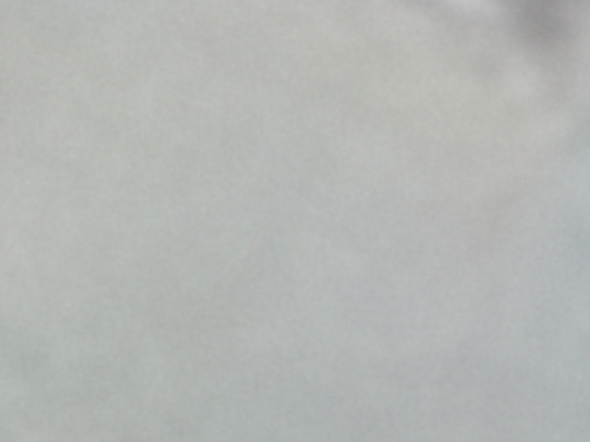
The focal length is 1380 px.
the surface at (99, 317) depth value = 0.126m
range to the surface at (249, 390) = 0.126m
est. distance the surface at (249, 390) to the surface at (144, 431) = 0.012m
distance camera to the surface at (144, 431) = 0.130m
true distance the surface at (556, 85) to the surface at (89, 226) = 0.043m
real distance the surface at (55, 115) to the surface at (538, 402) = 0.048m
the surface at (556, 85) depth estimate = 0.107m
